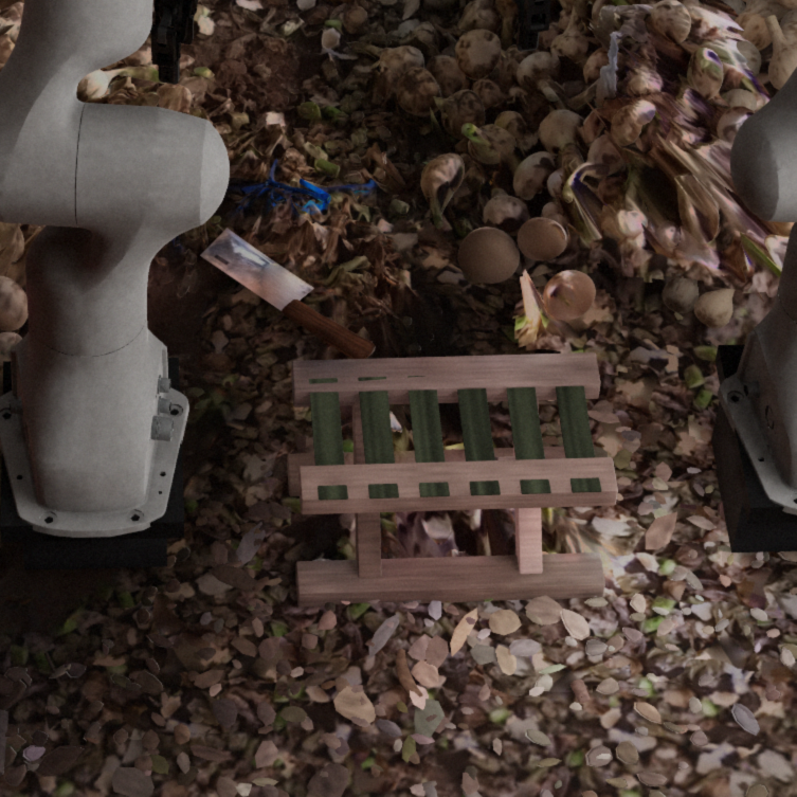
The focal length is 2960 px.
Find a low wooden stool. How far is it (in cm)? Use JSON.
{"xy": [469, 579], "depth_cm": 289.2}
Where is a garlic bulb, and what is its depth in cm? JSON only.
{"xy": [523, 180], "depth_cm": 322.2}
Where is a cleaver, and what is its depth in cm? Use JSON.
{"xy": [236, 250], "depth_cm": 316.5}
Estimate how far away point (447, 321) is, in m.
3.123
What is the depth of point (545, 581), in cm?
289.2
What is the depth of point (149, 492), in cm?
276.7
